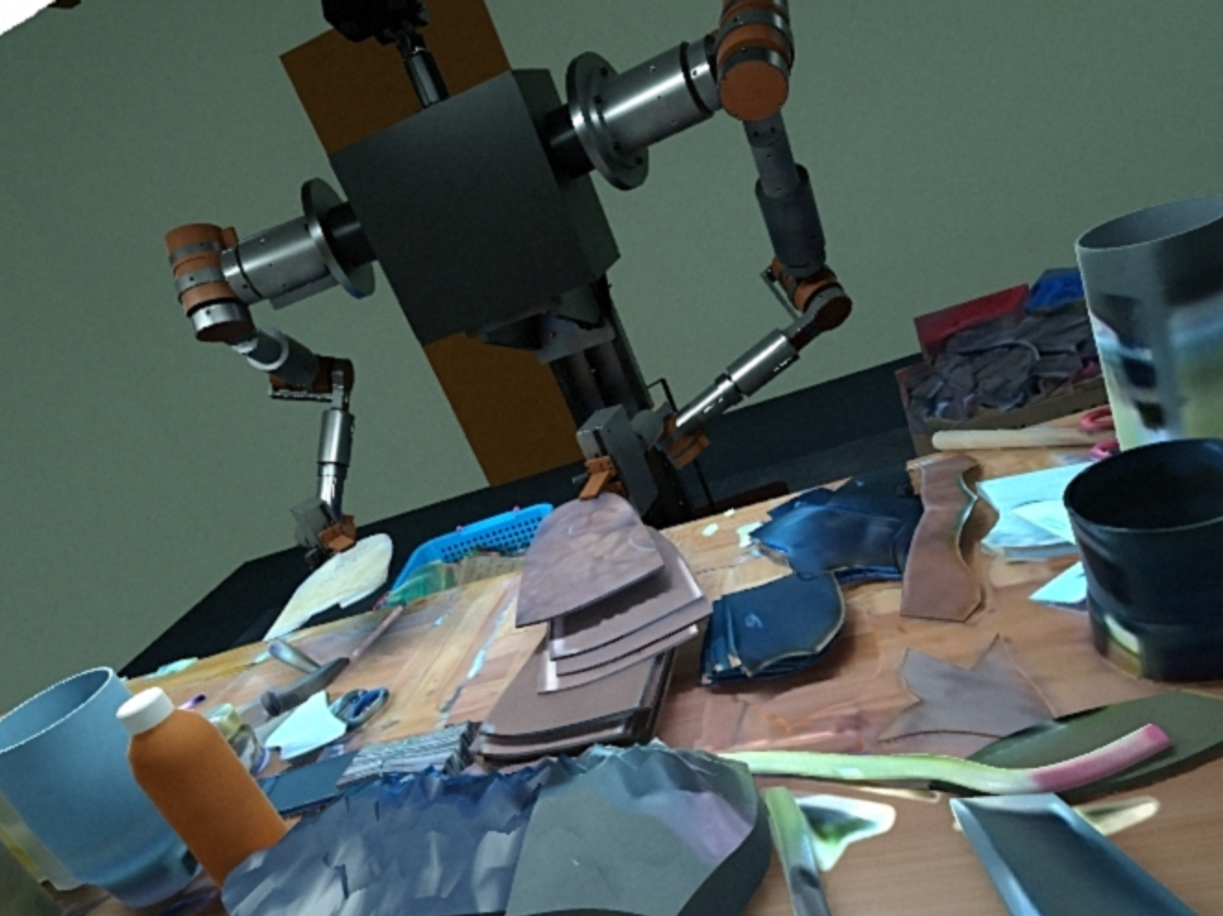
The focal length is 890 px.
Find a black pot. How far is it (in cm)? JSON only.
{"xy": [1168, 530], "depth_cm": 58.7}
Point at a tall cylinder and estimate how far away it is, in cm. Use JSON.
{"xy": [1170, 294], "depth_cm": 71.7}
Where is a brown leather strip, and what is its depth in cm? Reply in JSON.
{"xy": [941, 573], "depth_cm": 86.4}
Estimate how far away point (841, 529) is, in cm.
96.6
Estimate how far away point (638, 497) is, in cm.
124.3
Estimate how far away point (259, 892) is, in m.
0.732
